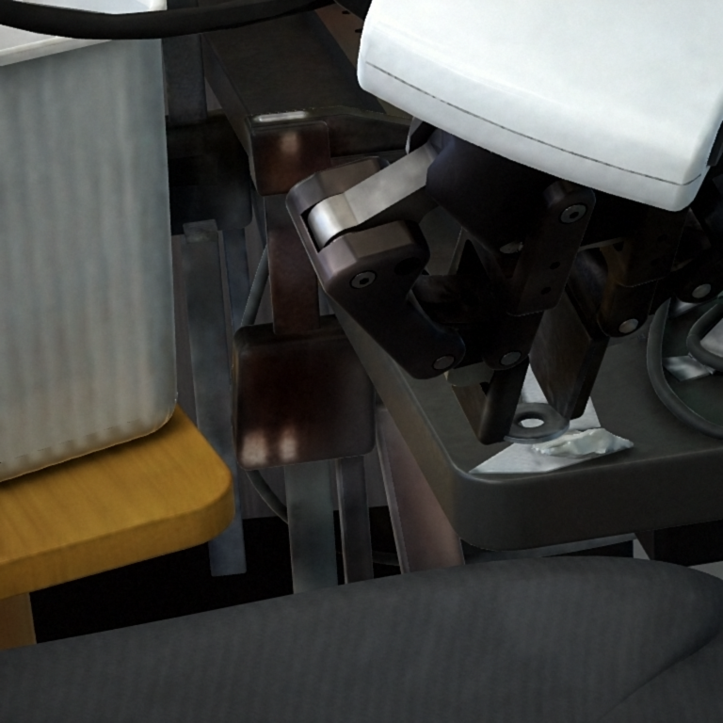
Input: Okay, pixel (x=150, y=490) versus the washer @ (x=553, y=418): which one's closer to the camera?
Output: The washer @ (x=553, y=418).
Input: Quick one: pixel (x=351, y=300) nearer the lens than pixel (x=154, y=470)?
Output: Yes.
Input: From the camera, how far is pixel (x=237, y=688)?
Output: About 66.9cm.
